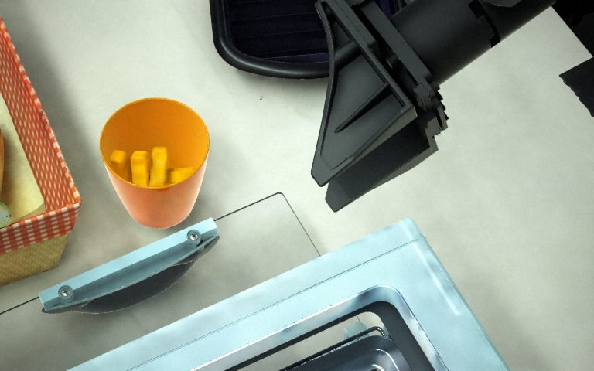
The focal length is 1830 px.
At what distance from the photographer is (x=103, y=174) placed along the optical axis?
4.519ft

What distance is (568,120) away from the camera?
141.1 cm

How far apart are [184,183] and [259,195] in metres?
0.099

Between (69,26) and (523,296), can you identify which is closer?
(523,296)

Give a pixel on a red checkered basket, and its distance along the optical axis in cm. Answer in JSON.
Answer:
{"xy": [37, 250], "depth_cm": 129.2}

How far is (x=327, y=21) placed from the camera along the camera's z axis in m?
1.196

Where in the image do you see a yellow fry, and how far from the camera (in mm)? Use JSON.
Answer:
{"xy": [157, 154], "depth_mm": 1337}

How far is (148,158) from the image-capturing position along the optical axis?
132.9 cm

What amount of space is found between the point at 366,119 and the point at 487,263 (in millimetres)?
205

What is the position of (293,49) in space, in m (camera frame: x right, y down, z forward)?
(-0.003, -0.108, 1.440)

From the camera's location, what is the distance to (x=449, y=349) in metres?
1.073

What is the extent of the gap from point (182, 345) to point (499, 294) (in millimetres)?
333

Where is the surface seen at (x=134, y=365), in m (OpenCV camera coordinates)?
(-0.094, 0.105, 1.065)

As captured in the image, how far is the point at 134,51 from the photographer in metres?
1.440

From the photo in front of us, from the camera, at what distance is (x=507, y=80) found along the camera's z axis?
1.430m

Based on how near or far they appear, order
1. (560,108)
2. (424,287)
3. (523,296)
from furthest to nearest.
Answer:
1. (560,108)
2. (523,296)
3. (424,287)

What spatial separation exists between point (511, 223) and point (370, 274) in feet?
0.936

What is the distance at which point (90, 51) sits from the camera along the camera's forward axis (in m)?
1.439
